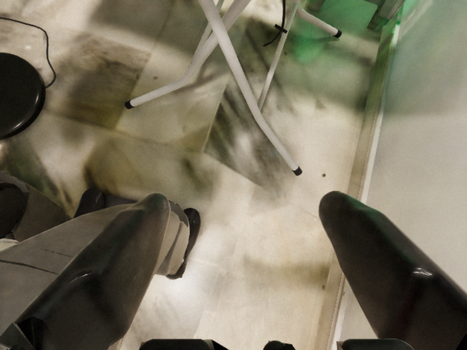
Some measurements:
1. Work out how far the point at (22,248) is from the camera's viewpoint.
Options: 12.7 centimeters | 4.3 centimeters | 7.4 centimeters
12.7 centimeters
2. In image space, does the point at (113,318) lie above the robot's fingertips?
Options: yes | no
no
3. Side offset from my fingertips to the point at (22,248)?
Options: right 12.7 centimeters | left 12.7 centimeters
left 12.7 centimeters
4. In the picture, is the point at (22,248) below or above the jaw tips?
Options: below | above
below
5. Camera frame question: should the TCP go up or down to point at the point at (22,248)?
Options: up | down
down
